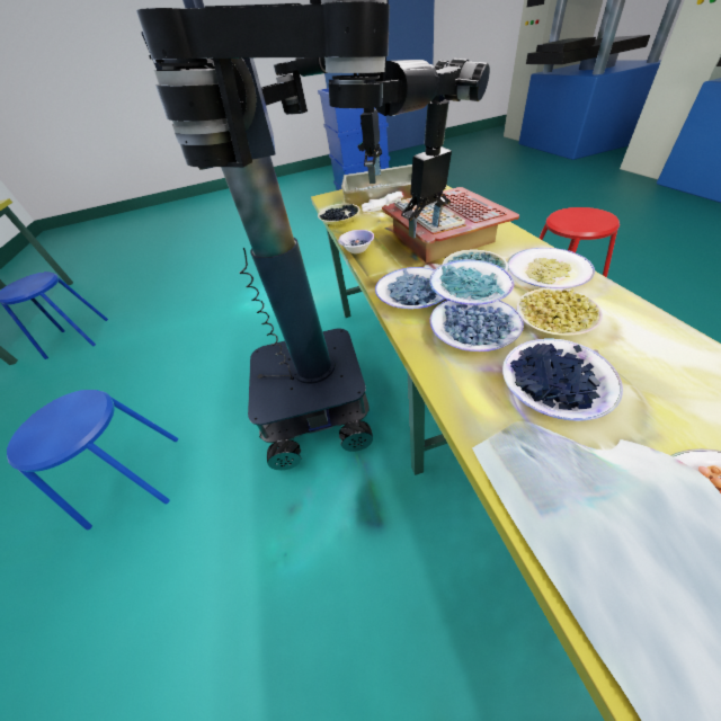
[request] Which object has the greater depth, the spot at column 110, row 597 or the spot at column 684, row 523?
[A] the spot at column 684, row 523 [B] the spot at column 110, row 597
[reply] [B]
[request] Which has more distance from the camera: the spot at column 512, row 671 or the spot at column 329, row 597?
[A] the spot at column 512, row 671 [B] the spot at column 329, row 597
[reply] [B]
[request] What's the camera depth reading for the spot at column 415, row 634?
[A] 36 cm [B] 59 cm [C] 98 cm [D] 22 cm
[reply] [C]
